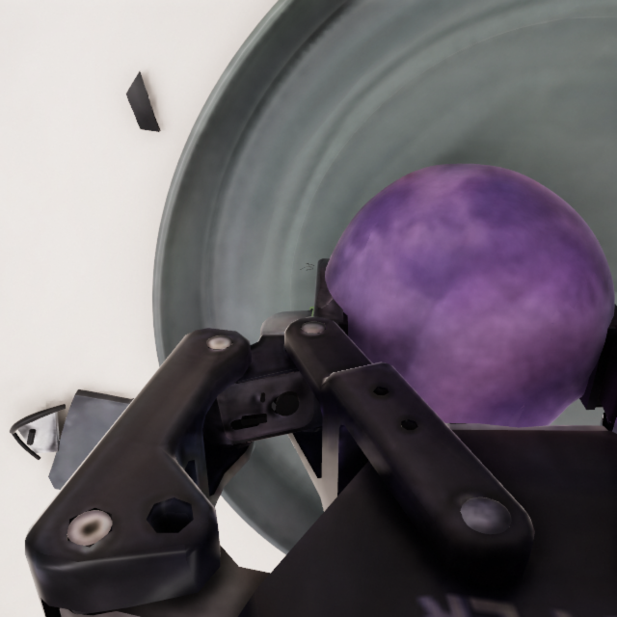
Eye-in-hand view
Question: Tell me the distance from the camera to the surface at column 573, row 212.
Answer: 13.1 cm.

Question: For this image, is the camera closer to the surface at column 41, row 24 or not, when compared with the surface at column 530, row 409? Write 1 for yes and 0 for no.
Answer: 0

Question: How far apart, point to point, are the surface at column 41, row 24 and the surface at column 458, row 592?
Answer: 18.1 cm.

